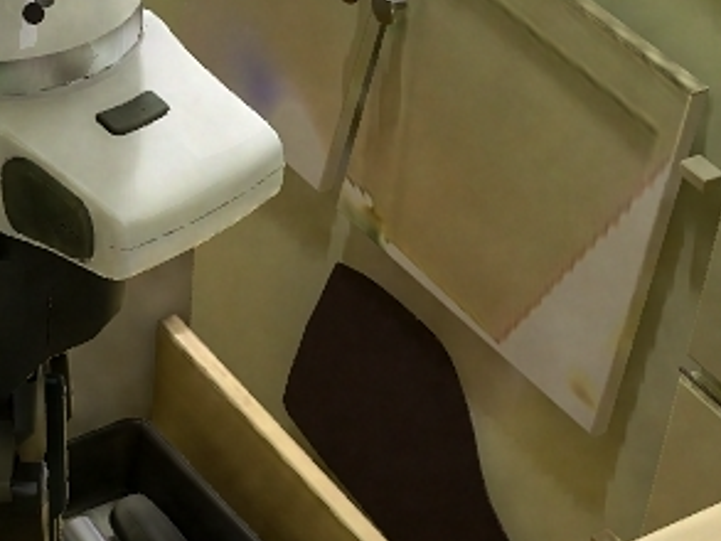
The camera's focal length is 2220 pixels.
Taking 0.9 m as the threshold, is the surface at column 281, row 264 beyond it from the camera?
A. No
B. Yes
B.

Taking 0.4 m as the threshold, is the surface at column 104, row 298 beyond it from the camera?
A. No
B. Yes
B.

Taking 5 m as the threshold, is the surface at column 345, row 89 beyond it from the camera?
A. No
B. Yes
A.

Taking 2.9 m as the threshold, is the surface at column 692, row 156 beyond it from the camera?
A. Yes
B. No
B.

